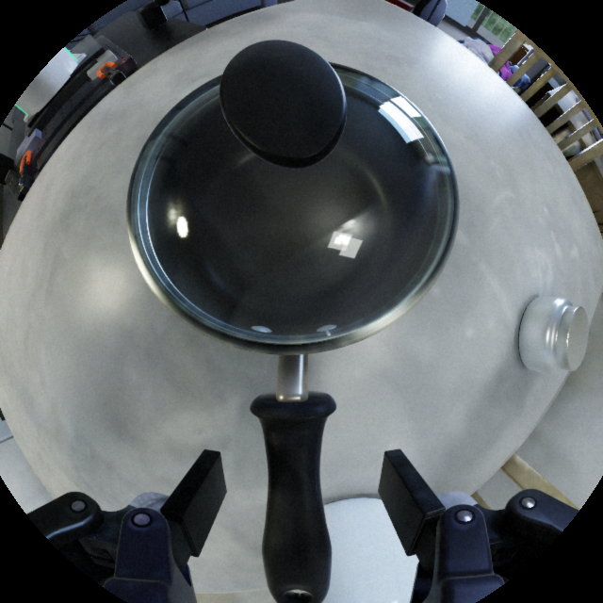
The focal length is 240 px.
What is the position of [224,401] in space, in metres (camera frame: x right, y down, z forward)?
(-0.062, 0.081, 0.175)

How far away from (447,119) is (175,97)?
306 mm

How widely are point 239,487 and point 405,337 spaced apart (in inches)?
8.06

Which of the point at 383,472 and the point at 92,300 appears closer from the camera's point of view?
the point at 383,472

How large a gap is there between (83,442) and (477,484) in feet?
1.621

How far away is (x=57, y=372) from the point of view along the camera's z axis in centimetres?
17.6

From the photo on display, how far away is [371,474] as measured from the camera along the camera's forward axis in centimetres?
17.5

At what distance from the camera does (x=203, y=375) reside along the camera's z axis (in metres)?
0.176

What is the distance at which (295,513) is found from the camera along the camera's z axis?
0.239 ft

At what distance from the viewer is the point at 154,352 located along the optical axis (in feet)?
0.576

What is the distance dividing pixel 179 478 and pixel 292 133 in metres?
0.282

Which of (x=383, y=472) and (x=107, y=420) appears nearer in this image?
(x=383, y=472)

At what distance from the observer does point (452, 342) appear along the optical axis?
0.175 meters

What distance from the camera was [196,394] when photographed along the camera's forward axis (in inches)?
6.91

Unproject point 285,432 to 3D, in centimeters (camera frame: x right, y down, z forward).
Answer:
(-0.7, 5.3, 8.6)

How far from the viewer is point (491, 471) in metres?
0.175
